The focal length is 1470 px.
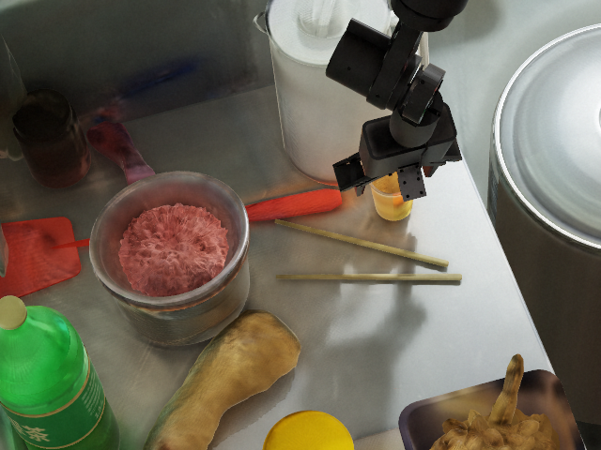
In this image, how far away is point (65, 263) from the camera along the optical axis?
181.4 centimetres

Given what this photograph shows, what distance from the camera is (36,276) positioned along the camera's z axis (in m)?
1.808

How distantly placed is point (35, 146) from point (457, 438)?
633mm

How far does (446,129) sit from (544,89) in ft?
1.707

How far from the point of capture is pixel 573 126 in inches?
78.47

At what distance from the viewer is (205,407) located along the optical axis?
1.650m

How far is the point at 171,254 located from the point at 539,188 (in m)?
0.553

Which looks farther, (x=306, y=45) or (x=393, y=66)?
(x=306, y=45)

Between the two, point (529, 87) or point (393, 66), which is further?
point (529, 87)

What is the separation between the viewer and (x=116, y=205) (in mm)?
1714

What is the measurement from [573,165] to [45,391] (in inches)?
32.93

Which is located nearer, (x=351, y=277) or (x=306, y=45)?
(x=306, y=45)

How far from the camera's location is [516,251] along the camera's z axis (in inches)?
81.42

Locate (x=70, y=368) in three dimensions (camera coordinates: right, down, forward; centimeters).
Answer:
(-22.8, 14.3, 146.3)

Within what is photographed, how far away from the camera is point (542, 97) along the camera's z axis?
2.031 meters

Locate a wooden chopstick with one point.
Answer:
(397, 277)

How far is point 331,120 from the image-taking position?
1722 millimetres

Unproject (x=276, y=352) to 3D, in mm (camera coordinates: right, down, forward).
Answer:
(-27, 145, 1682)
